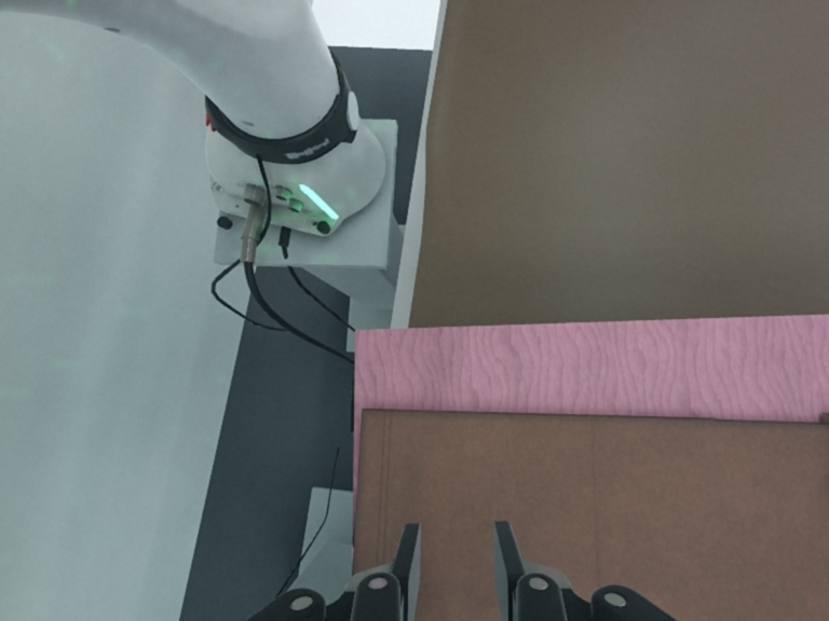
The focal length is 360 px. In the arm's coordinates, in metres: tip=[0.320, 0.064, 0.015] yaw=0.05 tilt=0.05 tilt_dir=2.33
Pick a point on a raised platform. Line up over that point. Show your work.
Raised platform: pixel (759, 355)
Spot straight below the gripper: (460, 484)
Offset right in the picture ~ 0.187 m
Offset up in the picture ~ 0.077 m
Picture right, in the arm's axes = (cos(yaw), sin(yaw)) = (cos(0.05), sin(0.05)) = (0.999, 0.050)
Picture up, in the arm's axes = (-sin(yaw), cos(yaw)) = (-0.050, 0.999)
Move = offset right * picture right + offset up * picture up = 0.187 * (0.999, 0.050) + 0.077 * (-0.050, 0.999) = (0.183, 0.086) m
Target = tip + move = (0.320, 0.064) + (0.183, 0.086) = (0.503, 0.150) m
Distance to move = sqrt(0.183**2 + 0.086**2) = 0.202 m
Lined up before the move (within 0.02 m)? 0.202 >= 0.02, so no
